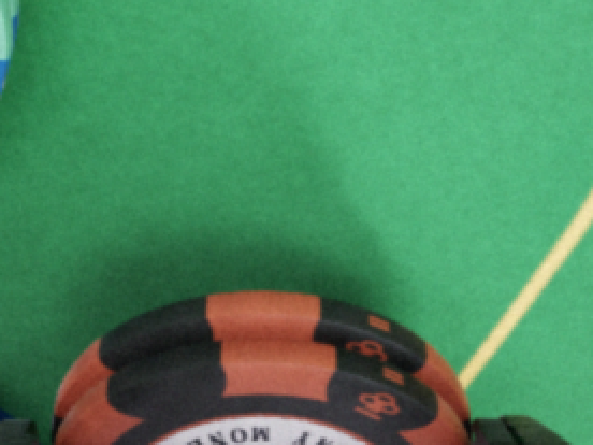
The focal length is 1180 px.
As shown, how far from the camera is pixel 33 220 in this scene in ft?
0.407

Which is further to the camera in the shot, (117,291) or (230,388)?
(117,291)

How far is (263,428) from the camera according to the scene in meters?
0.103

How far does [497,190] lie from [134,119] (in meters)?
0.038

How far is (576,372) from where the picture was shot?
0.473 feet

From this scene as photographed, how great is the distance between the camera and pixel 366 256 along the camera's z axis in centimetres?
12.9

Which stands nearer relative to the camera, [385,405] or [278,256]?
[385,405]

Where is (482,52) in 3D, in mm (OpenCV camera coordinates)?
(17, -16, 108)

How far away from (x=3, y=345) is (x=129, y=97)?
4.2 cm

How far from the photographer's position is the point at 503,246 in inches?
5.02

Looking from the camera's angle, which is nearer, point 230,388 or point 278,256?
point 230,388

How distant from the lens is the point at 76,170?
119mm

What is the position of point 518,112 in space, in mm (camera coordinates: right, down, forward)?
(22, -11, 114)

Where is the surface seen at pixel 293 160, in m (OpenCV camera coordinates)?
(0.000, -0.006, 0.118)

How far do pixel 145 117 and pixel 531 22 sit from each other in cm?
3.8

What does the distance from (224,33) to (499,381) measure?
0.062m

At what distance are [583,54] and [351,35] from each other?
0.022 m

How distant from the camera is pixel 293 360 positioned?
9.7cm

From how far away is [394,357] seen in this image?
4.02 inches

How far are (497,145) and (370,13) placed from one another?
2.1cm

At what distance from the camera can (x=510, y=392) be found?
0.482 ft
